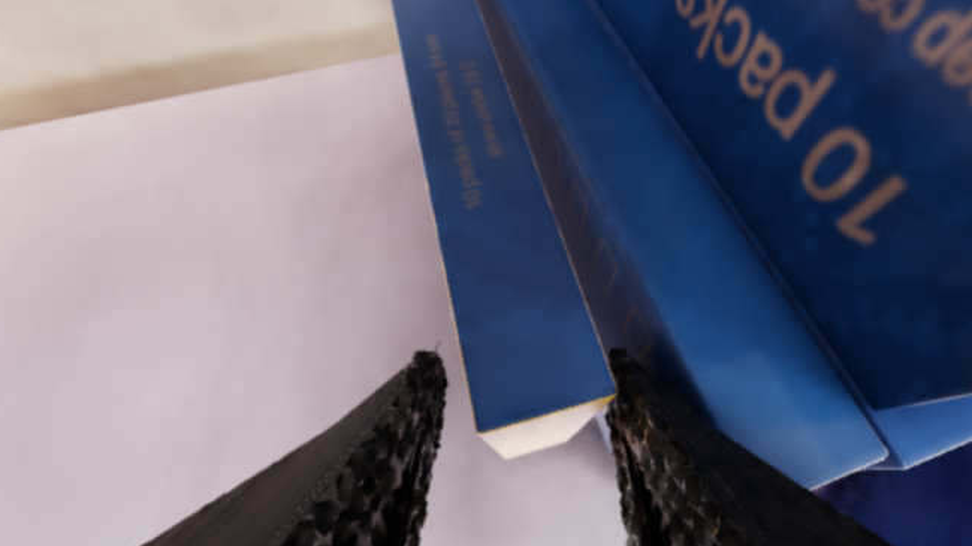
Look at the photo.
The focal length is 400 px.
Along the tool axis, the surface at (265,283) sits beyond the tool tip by 90 mm.
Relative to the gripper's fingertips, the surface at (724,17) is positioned 39 mm to the right, 75 mm up and 19 mm forward.
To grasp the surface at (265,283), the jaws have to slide left.
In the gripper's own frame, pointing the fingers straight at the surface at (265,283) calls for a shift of 126 mm to the left and 31 mm down.
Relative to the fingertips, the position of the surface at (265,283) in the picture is higher.
